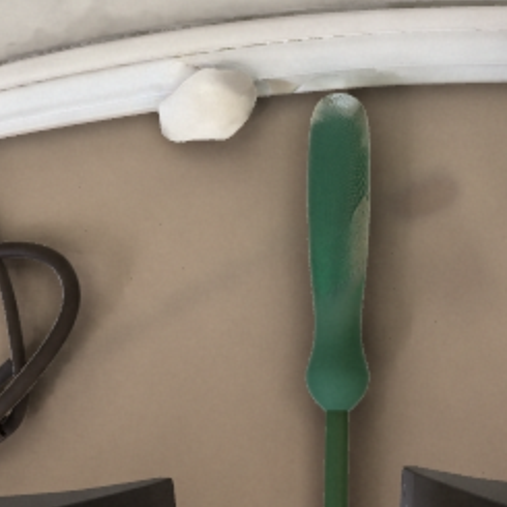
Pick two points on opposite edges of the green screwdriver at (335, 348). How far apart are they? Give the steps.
True span ≈ 1.6 cm
Endpoints: (312, 348), (363, 348)
Apparent span = 363 - 312 = 51 px
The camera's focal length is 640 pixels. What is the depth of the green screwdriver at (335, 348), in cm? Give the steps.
Distance = focal length * true span / apparent span = 640 * 1.6 / 51 = 20.1 cm
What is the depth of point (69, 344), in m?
0.215
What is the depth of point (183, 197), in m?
0.231
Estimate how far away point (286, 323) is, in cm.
21.6
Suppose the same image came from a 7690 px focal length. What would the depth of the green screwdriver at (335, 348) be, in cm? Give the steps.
Distance = focal length * true span / apparent span = 7690 * 1.6 / 51 = 241.3 cm
